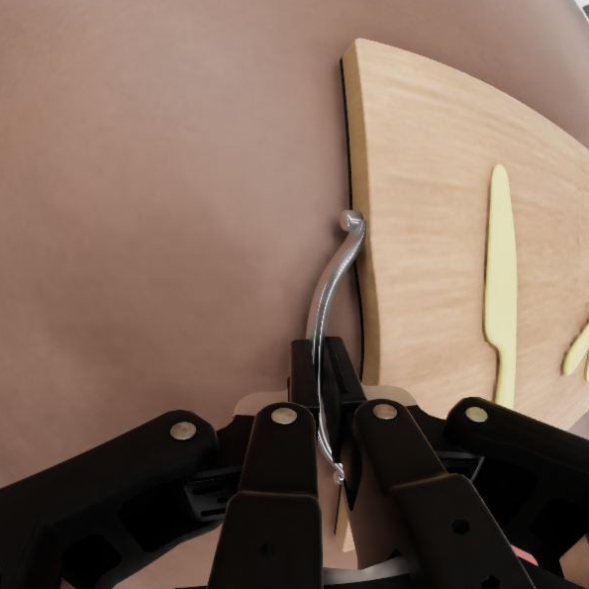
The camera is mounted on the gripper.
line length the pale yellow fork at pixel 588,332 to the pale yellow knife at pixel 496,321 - 4.9 inches
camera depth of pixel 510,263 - 3.9 inches
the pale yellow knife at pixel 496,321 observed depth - 4.0 inches
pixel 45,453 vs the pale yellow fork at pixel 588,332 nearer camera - Pixel 45,453
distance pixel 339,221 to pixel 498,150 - 3.1 inches
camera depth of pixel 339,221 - 3.9 inches
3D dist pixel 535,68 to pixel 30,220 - 11.7 inches
